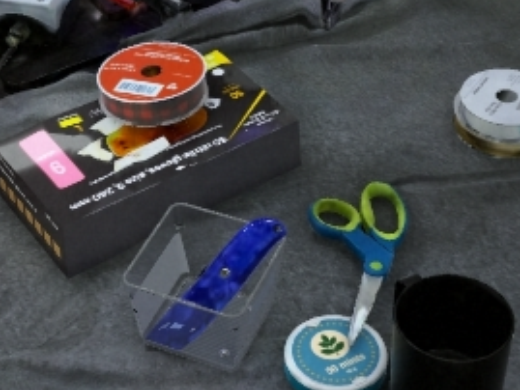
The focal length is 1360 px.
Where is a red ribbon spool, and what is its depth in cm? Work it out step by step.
Location: (165, 93)
Opposite edges: (96, 84), (206, 84)
Size in the image = 206 - 96 = 110 px
True size ≈ 9.9 cm
Depth = focal length * true size / size in the image = 1360 * 9.9 / 110 = 122.4 cm
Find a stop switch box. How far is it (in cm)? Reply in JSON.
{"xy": [47, 0], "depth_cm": 137.4}
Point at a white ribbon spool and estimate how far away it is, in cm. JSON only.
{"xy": [497, 101], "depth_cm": 122.9}
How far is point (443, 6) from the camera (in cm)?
142.1
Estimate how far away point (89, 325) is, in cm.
110.3
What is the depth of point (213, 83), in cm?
124.6
